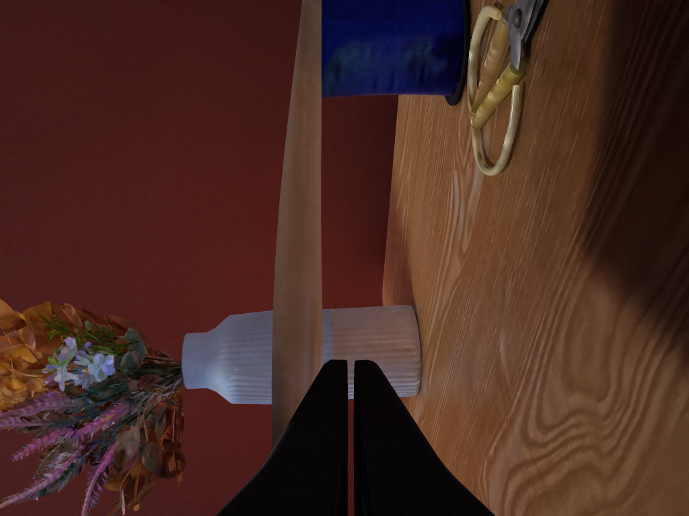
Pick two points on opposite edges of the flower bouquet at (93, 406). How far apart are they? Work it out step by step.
Real size ≈ 20.5 cm
Opposite edges: (93, 313), (93, 507)
Size in the image = 507 - 313 = 194 px
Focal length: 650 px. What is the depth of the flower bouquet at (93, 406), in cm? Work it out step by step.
Distance = focal length * real size / size in the image = 650 * 20.5 / 194 = 68.7 cm
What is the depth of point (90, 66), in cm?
94.1
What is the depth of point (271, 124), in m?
0.970
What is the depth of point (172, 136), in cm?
96.5
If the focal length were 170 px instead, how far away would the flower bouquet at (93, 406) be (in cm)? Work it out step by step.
Distance = focal length * real size / size in the image = 170 * 20.5 / 194 = 18.0 cm
